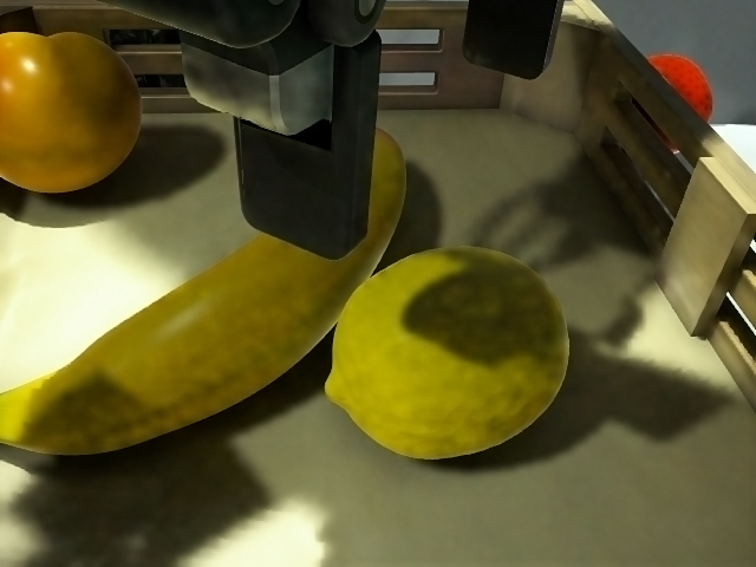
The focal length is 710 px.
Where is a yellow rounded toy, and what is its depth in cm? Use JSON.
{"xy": [396, 359], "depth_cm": 16.2}
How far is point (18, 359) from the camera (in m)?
0.211
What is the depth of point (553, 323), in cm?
17.1
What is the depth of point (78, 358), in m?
0.177
